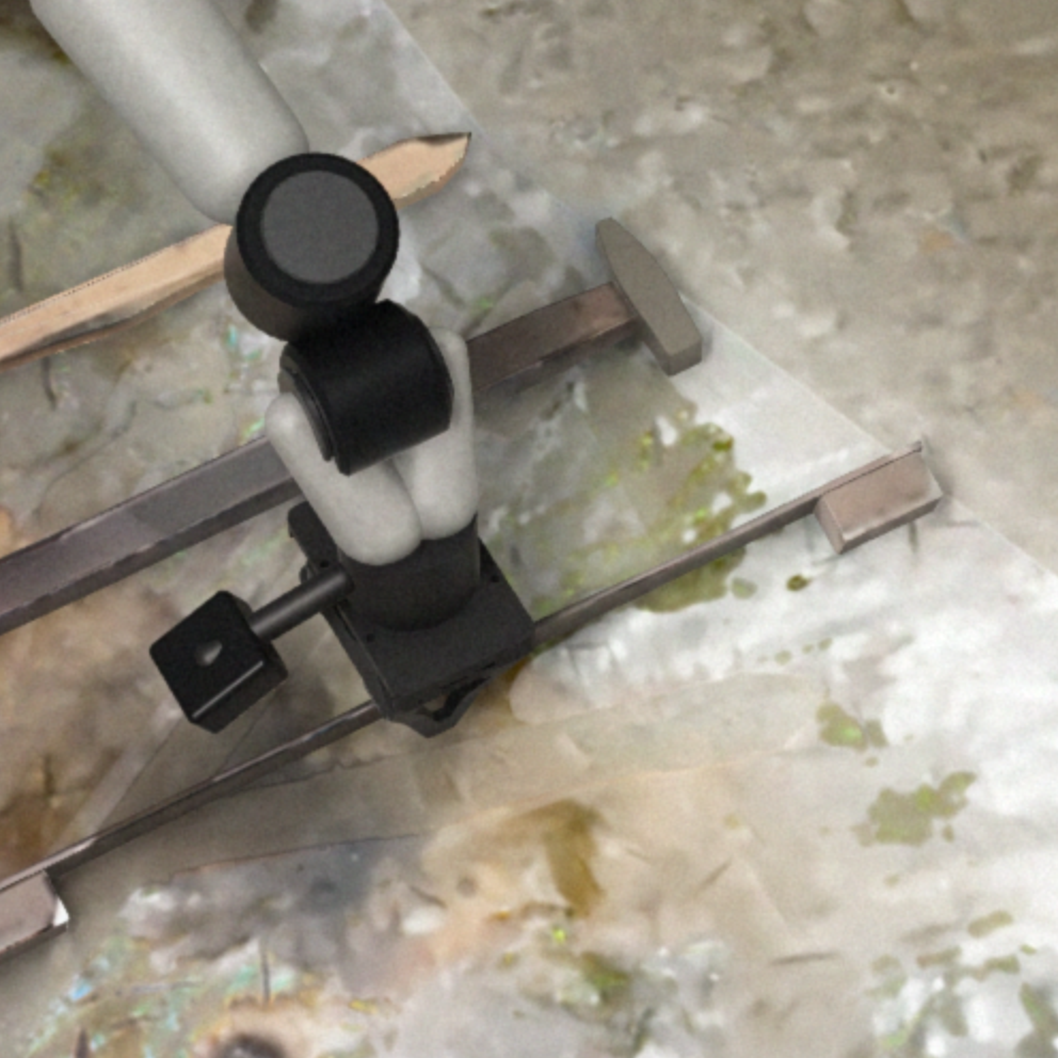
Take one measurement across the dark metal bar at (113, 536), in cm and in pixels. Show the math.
Real span ≈ 3.0 cm
Opposite edges: (102, 511), (132, 575)
Span in pixels = √((132 - 102)² + (575 - 511)²) = 71 px
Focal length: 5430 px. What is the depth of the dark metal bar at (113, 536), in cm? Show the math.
Depth = focal length · real span / span in pixels = 5430 · 3.0 / 71 = 229.4 cm
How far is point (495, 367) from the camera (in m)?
2.377
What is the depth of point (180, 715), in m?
2.300
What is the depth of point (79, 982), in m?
2.230
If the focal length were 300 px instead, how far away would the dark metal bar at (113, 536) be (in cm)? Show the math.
Depth = focal length · real span / span in pixels = 300 · 3.0 / 71 = 12.7 cm
